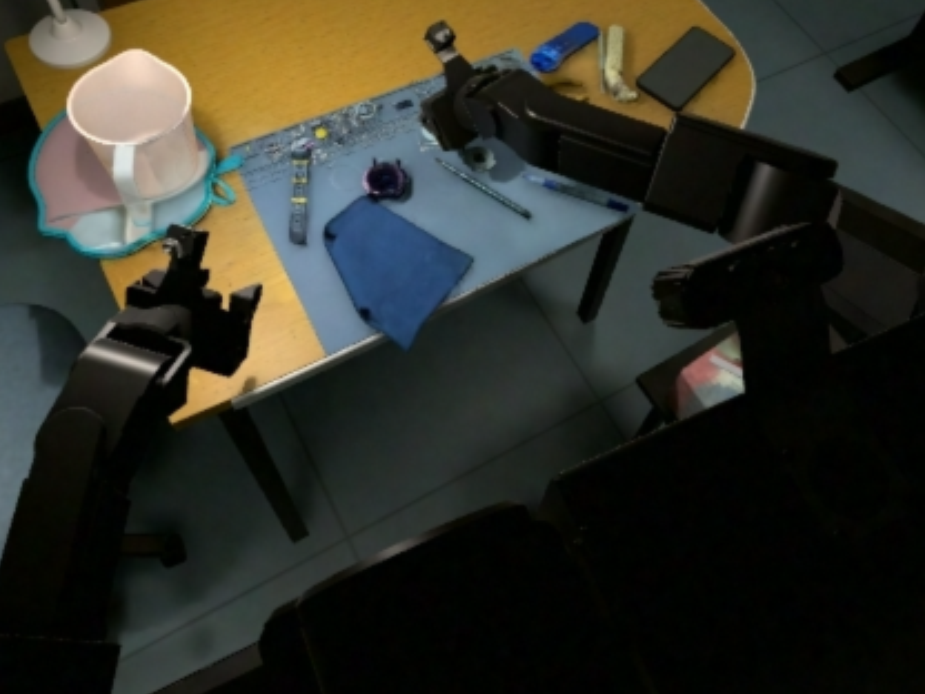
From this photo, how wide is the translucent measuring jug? 4.7 in
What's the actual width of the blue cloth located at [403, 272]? 6.7 in
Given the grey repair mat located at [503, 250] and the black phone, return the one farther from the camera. The black phone
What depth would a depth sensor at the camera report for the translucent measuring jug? 39.1 in
